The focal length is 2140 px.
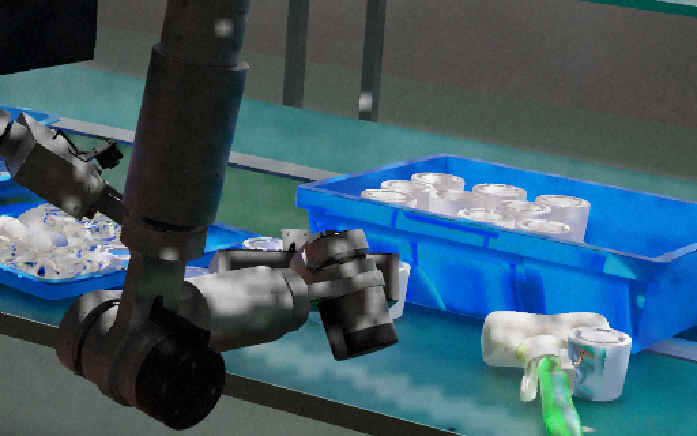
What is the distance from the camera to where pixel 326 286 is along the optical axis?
1693 millimetres

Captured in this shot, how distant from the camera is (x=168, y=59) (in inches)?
56.10

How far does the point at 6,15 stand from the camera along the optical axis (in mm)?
1592

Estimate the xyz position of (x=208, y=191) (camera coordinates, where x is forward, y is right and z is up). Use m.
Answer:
(1.453, -0.095, 0.018)

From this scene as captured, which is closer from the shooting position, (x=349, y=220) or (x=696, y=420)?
(x=696, y=420)

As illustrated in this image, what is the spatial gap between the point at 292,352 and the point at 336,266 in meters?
0.36

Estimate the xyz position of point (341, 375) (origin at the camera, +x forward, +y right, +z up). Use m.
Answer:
(2.002, -0.007, -0.147)

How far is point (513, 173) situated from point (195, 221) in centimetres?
104.4

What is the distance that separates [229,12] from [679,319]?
0.91 meters

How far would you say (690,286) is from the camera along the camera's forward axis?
7.147 feet

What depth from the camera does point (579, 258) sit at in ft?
6.84

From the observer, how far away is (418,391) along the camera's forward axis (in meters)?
1.97

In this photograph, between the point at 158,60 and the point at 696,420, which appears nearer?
the point at 158,60

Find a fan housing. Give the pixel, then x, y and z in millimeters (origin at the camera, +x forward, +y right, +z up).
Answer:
[590, 353], at (1965, 222, -124)

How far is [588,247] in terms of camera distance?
208.3 centimetres

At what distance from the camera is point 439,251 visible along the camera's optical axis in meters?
2.19

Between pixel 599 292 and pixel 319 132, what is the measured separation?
105.9 centimetres
